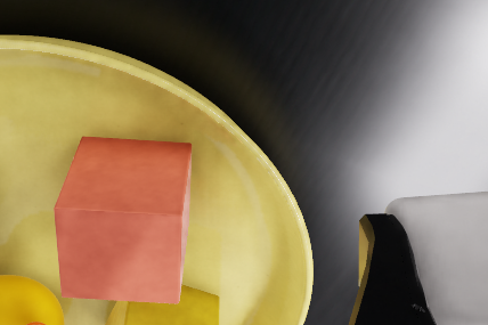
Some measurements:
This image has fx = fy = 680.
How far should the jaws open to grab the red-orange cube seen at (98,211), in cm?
About 4.1 centimeters
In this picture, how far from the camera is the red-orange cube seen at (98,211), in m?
About 0.186 meters
